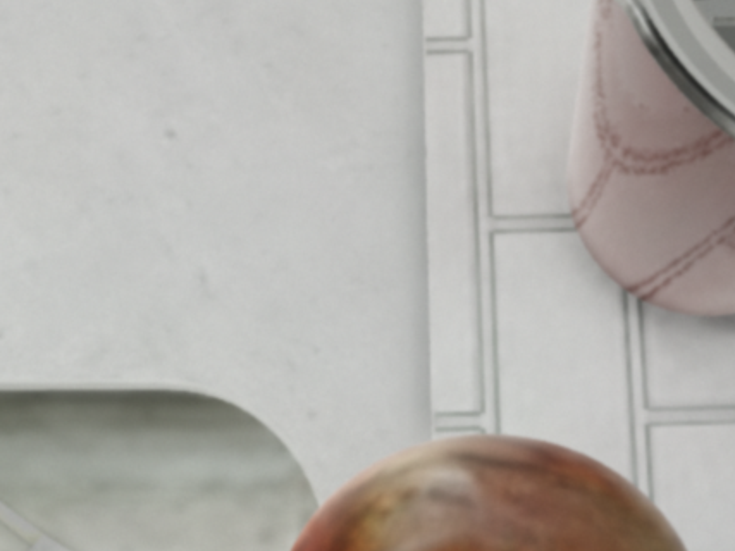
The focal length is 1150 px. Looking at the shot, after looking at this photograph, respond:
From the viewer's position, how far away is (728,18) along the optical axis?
0.155 meters

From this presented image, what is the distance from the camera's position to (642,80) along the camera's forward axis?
6.48 inches

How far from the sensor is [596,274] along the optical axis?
11.30 inches

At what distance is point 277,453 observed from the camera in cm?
43.1

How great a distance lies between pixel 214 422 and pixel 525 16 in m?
0.201

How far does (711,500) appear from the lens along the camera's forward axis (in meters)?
0.274

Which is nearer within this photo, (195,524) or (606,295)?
(606,295)

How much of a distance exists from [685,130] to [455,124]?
13.9 centimetres

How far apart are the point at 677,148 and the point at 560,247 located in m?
0.119

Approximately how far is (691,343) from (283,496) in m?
0.199

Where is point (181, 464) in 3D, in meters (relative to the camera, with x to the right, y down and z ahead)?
(-0.069, 0.070, 0.435)

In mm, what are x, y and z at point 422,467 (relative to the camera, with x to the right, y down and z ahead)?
(8, 26, 156)

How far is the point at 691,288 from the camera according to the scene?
24.5 cm

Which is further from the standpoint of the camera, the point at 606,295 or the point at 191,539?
the point at 191,539

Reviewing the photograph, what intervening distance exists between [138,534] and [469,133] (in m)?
0.221

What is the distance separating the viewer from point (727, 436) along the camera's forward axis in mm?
276

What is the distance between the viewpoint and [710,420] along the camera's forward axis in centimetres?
27.7

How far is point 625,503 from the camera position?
0.154 m

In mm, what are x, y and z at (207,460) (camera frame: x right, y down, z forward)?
(-59, 69, 434)

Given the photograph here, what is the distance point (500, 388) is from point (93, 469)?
0.210 meters
